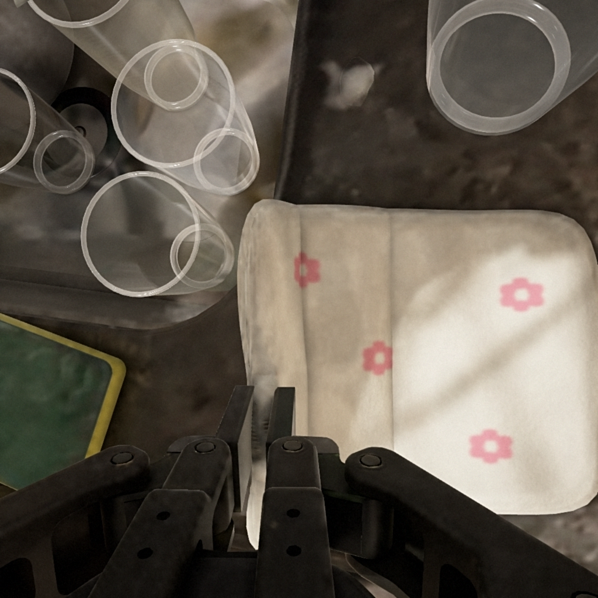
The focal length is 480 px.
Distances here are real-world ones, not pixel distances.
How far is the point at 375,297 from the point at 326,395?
5.3 centimetres

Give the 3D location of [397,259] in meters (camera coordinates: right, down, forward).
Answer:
(0.049, -0.019, 0.235)

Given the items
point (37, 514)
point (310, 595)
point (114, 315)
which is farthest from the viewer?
point (114, 315)

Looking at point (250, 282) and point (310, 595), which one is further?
point (250, 282)

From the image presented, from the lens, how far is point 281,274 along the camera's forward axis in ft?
0.648

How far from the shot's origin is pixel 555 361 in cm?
22.3

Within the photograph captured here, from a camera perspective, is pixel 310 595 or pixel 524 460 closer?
pixel 310 595

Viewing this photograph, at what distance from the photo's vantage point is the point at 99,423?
0.249 metres

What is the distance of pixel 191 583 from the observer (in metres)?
0.079

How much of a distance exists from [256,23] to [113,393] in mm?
339

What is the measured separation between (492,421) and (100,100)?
42.0cm

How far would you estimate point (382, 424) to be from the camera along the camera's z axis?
230 millimetres

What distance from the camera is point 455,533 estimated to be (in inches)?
3.43

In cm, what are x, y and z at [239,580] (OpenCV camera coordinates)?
(-1.0, 4.7, 8.0)

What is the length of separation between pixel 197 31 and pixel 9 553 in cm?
44.1

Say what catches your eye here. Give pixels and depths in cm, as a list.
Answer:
- glass (127, 226): 35.3 cm

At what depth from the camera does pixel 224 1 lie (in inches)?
16.50

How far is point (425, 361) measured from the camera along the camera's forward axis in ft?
0.765
